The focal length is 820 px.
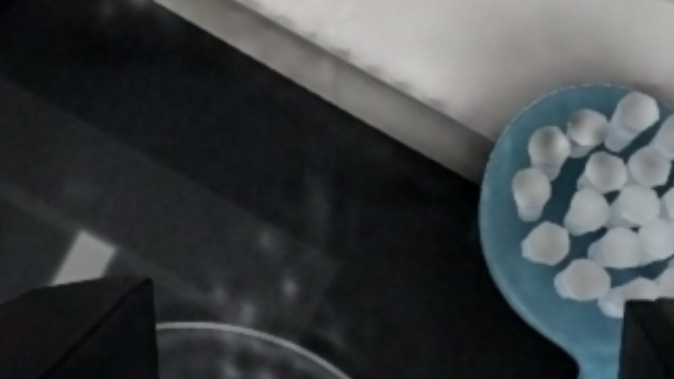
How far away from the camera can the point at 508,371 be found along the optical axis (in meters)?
0.138

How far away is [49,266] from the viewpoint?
14.8cm

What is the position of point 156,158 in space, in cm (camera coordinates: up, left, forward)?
(0.5, 3.0, 14.4)

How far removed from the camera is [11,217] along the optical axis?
148mm

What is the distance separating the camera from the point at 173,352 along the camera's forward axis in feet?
0.478

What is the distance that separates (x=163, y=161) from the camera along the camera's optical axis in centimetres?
14.4

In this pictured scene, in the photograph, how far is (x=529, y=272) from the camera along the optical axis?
0.406 ft

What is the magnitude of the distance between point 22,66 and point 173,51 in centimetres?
2.6

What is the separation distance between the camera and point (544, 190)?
11.3 centimetres

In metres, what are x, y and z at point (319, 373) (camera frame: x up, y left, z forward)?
(-0.031, 0.003, 0.142)

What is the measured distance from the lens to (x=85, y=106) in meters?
0.146

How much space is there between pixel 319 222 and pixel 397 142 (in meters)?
0.019

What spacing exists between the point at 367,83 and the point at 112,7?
0.149ft
